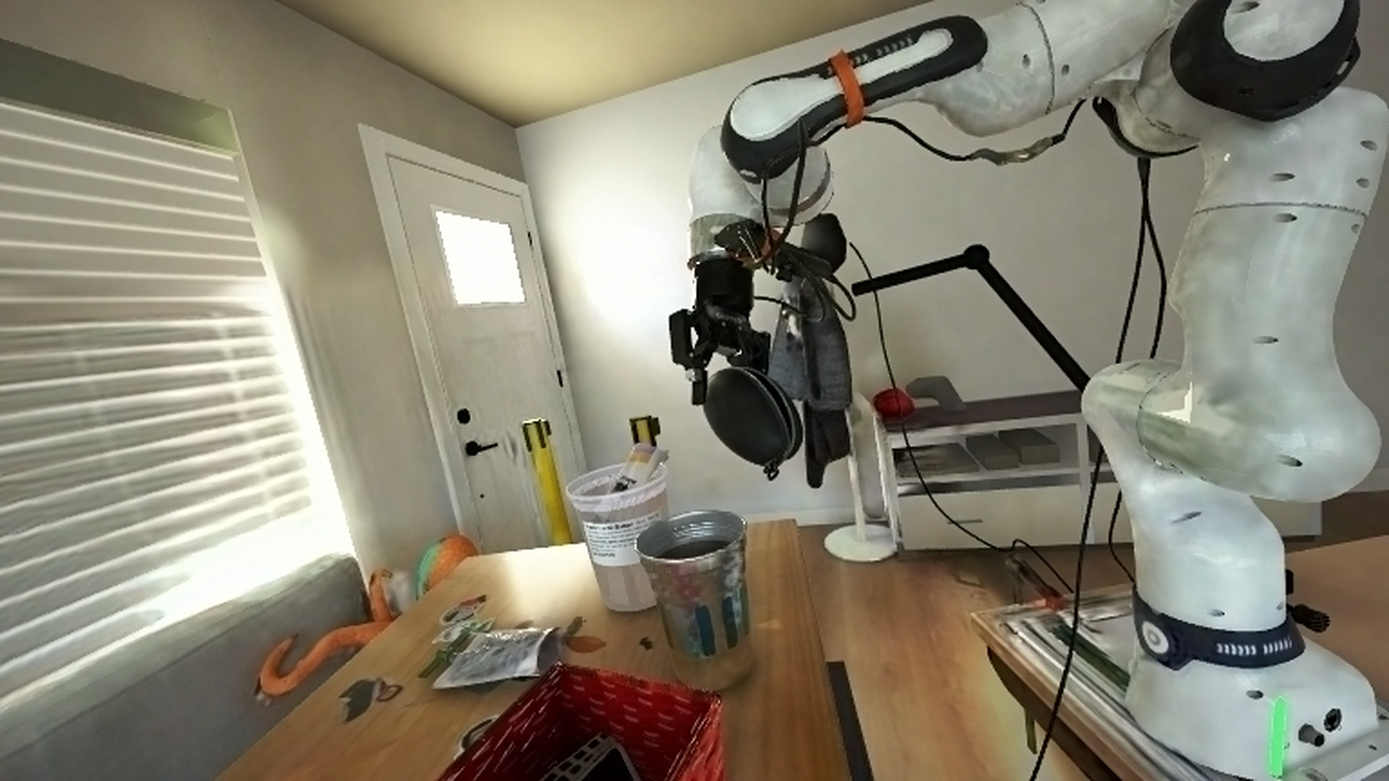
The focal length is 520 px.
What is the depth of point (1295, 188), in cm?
43.5
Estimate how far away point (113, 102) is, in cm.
121.9
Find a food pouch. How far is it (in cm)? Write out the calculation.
Position in the image: (543, 649)
Edge pixels: (446, 662), (562, 646)
Apparent span = √((562 - 446)² + (662 - 646)²) = 117 px
Physical span ≈ 11.9 cm
Depth = focal length × physical span / apparent span = 520 × 11.9 / 117 = 52.9 cm
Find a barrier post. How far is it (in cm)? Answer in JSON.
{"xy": [547, 470], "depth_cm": 182.9}
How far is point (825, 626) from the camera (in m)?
1.982
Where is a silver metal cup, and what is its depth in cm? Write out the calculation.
Position in the image: (704, 622)
Edge pixels: (656, 602), (748, 598)
Apparent span = √((748 - 656)² + (602 - 598)²) = 92 px
Physical span ≈ 7.6 cm
Depth = focal length × physical span / apparent span = 520 × 7.6 / 92 = 43.0 cm
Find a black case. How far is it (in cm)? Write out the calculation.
Position in the image: (737, 420)
Edge pixels: (727, 447), (777, 385)
Apparent span = √((777 - 727)² + (447 - 385)²) = 80 px
Physical span ≈ 8.3 cm
Depth = focal length × physical span / apparent span = 520 × 8.3 / 80 = 54.0 cm
